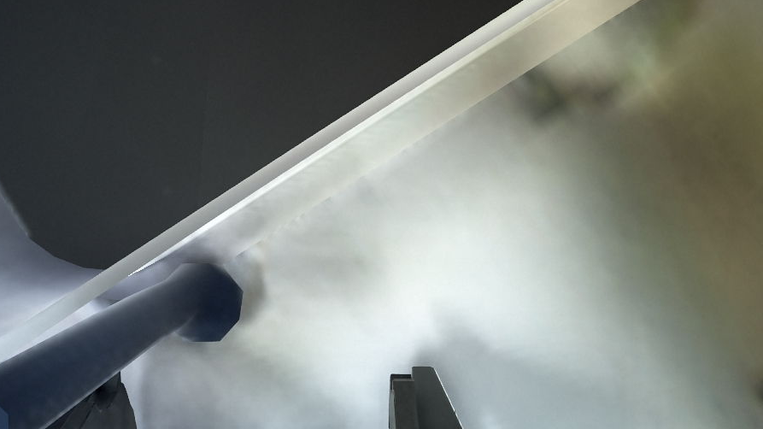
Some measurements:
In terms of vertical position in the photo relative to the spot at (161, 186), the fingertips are further down.
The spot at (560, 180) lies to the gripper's right.
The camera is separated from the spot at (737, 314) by 11cm.
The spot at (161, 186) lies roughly 3cm from the fingertips.
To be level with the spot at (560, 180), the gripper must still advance 2cm.
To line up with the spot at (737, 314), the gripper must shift right.
